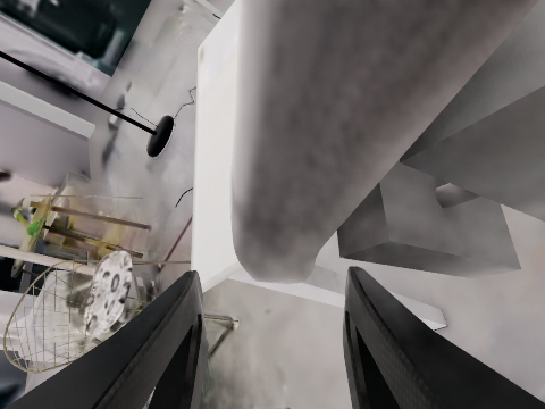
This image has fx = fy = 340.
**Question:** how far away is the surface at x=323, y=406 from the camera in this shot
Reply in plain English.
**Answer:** 108.1 cm.

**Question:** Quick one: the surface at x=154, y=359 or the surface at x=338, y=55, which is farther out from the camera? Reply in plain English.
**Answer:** The surface at x=154, y=359, by depth.

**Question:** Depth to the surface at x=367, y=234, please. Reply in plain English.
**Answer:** 6.6 cm or so.

